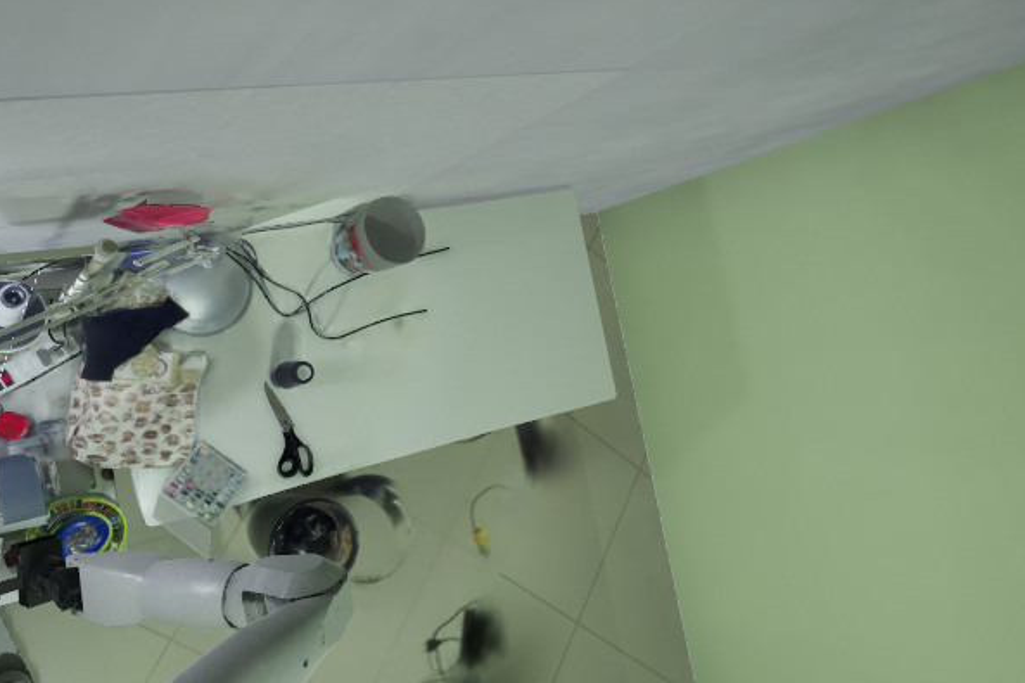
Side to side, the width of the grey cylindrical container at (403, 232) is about 20 centimetres.
